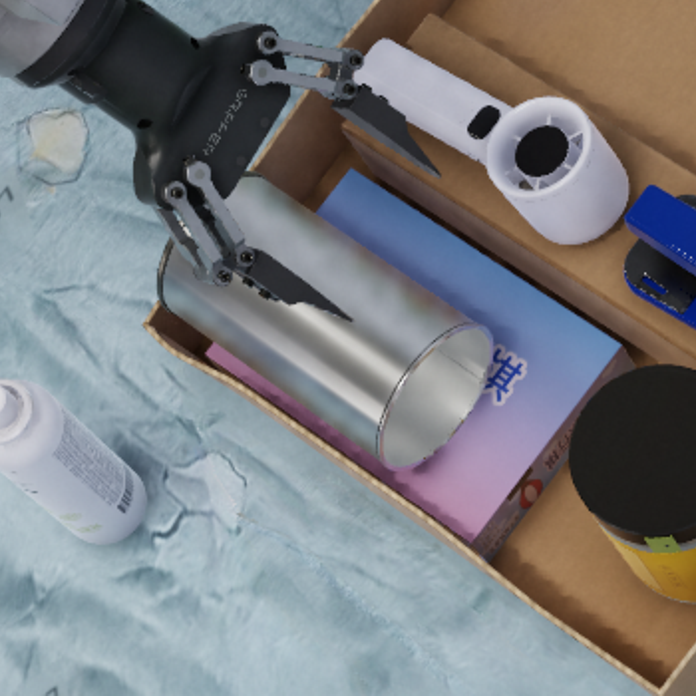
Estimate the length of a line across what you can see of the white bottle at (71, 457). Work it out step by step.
Real size: about 4.3 cm
Opposite edges: (34, 499), (93, 434)
Size in the image = sqrt((93 - 34)^2 + (499 - 434)^2) = 88 px
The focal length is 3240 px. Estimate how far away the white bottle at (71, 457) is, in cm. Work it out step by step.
Depth = focal length * real size / size in the image = 3240 * 4.3 / 88 = 158.3 cm
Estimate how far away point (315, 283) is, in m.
1.58
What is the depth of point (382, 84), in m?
1.64
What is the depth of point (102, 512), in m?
1.64
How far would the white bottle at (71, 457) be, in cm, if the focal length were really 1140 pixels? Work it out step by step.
Depth = focal length * real size / size in the image = 1140 * 4.3 / 88 = 55.7 cm
